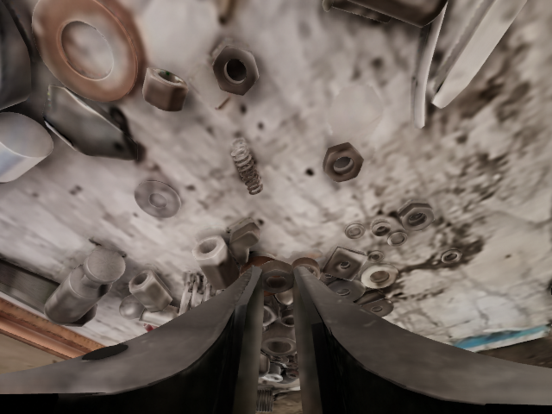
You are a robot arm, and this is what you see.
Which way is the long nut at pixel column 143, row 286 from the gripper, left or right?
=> Left
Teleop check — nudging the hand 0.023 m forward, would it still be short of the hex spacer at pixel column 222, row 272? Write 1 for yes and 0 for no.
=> 0
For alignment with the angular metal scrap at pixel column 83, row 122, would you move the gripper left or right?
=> Left
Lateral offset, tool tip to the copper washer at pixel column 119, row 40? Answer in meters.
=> 0.049 m left
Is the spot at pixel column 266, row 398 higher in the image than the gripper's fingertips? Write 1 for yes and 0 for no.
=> 0
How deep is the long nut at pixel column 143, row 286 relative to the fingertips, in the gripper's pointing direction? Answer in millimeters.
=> 13 mm
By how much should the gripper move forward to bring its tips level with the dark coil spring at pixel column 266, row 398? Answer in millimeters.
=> 6 mm
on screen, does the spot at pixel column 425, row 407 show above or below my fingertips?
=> Below
